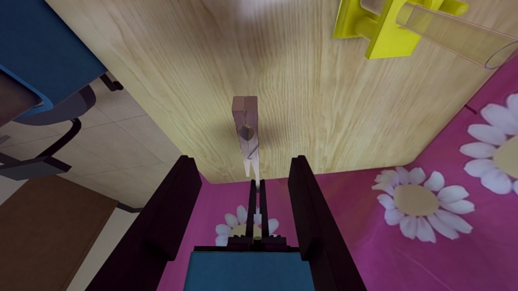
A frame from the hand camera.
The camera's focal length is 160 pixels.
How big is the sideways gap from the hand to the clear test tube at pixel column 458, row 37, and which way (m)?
0.130 meters to the right
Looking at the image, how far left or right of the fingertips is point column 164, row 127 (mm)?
193 millimeters to the left
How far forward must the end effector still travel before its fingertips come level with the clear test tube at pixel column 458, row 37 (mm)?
~52 millimeters
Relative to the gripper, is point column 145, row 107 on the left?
yes
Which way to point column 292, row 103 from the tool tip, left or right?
right
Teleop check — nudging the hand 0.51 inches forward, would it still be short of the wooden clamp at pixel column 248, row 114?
yes
